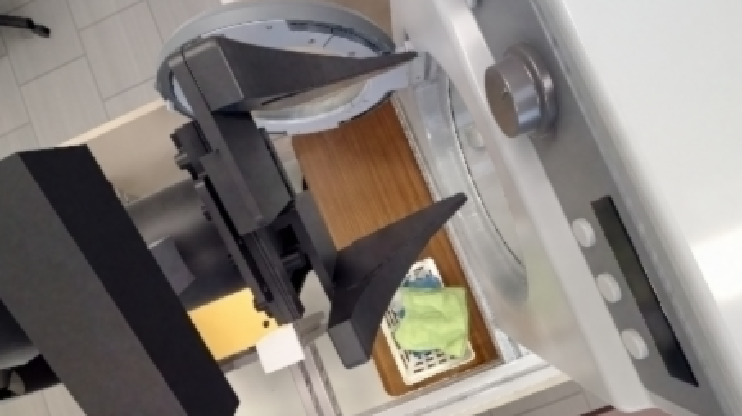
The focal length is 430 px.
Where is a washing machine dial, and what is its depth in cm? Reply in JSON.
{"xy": [518, 90], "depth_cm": 20.6}
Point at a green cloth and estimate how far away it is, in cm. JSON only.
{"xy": [431, 321], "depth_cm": 57.4}
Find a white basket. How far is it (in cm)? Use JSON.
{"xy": [428, 372], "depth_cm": 58.0}
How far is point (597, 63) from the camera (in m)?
0.169
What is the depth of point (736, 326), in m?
0.159
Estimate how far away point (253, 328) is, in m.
0.561
